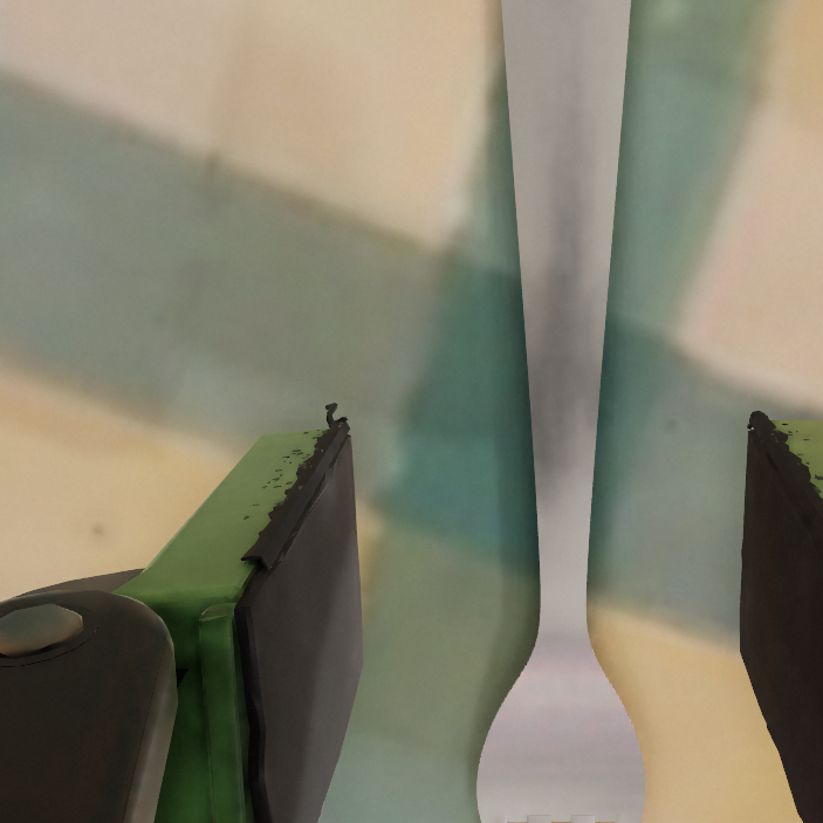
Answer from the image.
gap between jaw tips and the spot at pixel (518, 759)? In centimetres, please.
=> 5.3
gap between jaw tips and the spot at pixel (542, 112)? In centimetres, please.
=> 4.4
